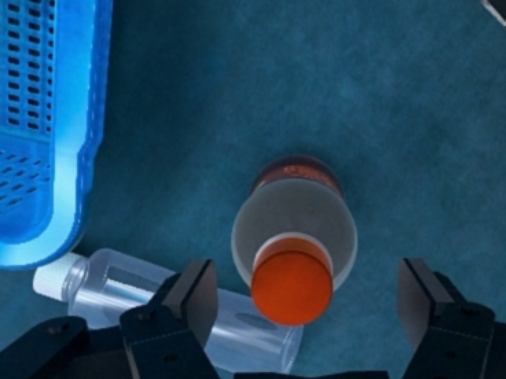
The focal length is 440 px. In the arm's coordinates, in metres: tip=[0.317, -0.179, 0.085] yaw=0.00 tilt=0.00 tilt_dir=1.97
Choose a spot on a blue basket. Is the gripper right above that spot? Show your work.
Blue basket: at (51, 213)
Going straight down, the gripper lands at: (307, 278)
Gap right in the image ≈ -0.116 m
Gap up in the image ≈ 0.012 m
Image right, in the arm's axes = (cos(yaw), sin(yaw)) = (cos(0.00), sin(0.00)) = (1.000, 0.000)
Image up, in the arm's axes = (-sin(yaw), cos(yaw)) = (0.000, 1.000)
Move = gap right · image right + gap up · image up = -0.116 · (1.000, 0.000) + 0.012 · (0.000, 1.000) = (-0.116, 0.012) m
New position = tip + move = (0.317, -0.179) + (-0.116, 0.012) = (0.201, -0.167) m
Length of the move = √((-0.116)² + 0.012²) = 0.117 m
Lined up (within 0.02 m)? 0.117 ≥ 0.02, so no
